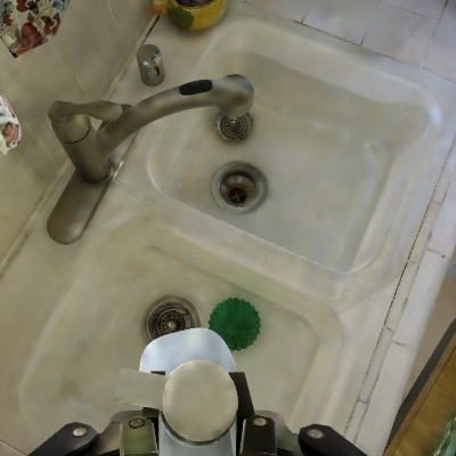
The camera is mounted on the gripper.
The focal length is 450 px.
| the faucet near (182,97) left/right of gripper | left |
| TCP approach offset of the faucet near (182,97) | 15.0 inches |
